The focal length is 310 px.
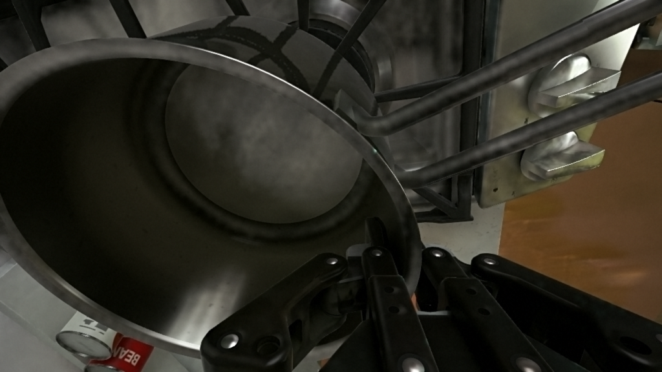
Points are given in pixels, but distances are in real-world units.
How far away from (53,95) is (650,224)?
2.056 m

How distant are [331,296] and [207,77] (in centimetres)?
14.1

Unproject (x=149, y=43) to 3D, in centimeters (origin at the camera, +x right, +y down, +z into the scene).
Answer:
(-4.5, -3.5, 7.6)

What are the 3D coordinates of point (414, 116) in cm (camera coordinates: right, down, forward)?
(2.4, -2.0, 8.6)

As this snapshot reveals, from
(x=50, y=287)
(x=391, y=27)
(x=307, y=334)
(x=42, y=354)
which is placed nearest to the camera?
(x=307, y=334)

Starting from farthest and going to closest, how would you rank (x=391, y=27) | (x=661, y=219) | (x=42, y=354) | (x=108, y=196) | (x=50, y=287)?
(x=661, y=219)
(x=42, y=354)
(x=391, y=27)
(x=108, y=196)
(x=50, y=287)

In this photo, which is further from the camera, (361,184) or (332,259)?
(361,184)

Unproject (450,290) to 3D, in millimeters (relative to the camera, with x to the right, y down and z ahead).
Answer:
(37, 32, 94)

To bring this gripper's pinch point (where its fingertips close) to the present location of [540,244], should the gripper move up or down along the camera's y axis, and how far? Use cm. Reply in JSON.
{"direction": "down", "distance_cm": 27.0}

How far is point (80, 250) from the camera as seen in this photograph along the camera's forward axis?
15.7 centimetres

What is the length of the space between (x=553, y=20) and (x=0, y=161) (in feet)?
1.065

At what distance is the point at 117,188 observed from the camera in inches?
7.17

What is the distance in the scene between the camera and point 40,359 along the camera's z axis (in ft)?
1.463

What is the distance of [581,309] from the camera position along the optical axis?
0.092 metres

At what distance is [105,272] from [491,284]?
18.9 cm

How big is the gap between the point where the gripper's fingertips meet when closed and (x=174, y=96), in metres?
0.149

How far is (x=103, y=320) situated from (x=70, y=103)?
0.358ft

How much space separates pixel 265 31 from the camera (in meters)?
0.125

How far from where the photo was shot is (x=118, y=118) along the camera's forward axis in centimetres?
17.3

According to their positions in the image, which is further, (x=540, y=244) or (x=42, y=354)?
(x=540, y=244)

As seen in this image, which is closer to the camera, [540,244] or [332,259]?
[332,259]

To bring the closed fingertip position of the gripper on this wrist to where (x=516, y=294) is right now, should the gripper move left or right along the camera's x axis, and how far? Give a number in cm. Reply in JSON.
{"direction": "right", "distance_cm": 4.0}

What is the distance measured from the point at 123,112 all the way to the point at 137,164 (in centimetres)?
3.7

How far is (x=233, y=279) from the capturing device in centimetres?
21.4

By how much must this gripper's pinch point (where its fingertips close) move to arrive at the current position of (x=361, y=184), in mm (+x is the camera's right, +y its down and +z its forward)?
(-8, -28, 45)

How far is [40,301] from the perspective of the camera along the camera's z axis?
0.435 metres

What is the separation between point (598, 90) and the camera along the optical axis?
23.1cm
